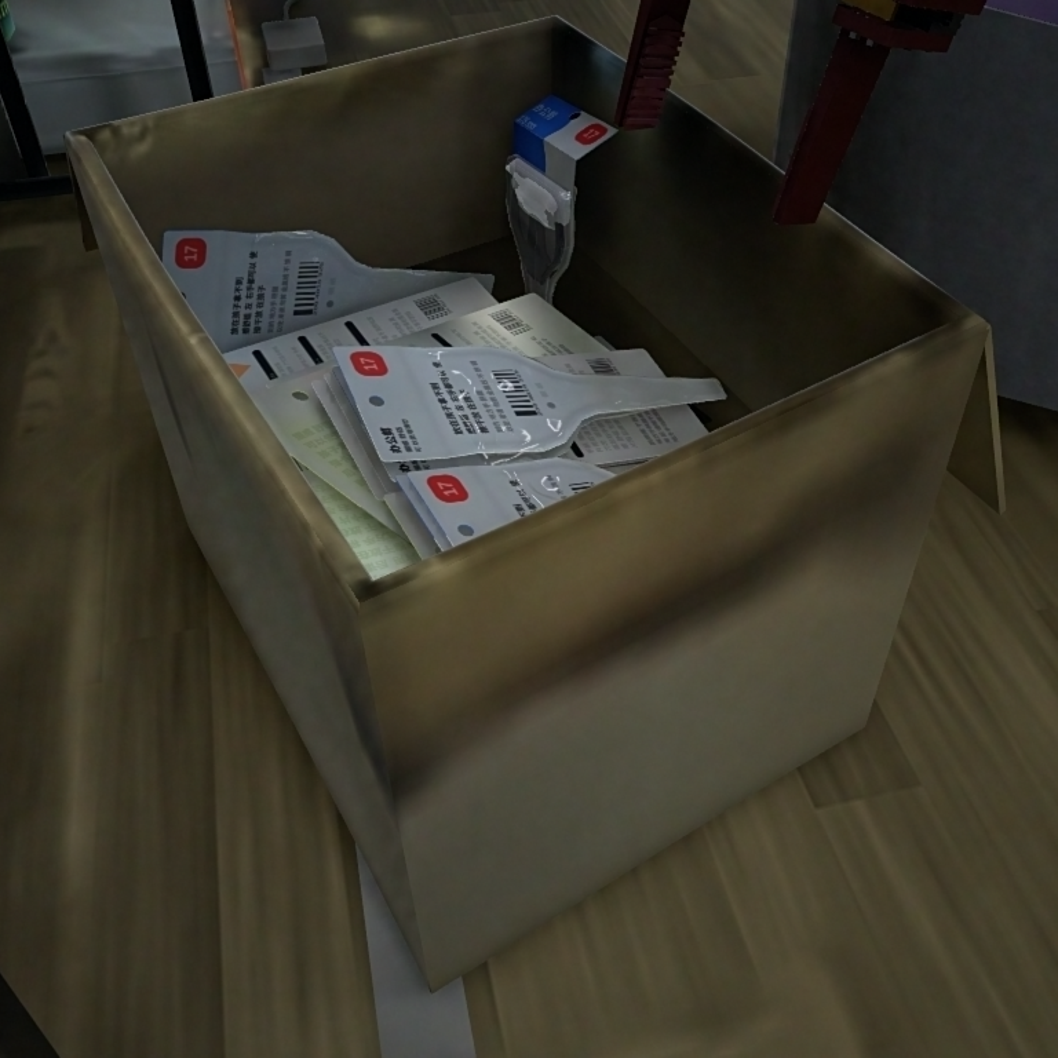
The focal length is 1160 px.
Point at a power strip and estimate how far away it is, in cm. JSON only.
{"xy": [298, 47], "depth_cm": 133.6}
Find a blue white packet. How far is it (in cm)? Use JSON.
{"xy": [546, 131], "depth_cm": 71.8}
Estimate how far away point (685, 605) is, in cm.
48.2
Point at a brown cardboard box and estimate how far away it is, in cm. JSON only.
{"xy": [679, 686], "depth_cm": 52.4}
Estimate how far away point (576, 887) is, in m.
0.595
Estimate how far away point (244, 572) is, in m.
0.606
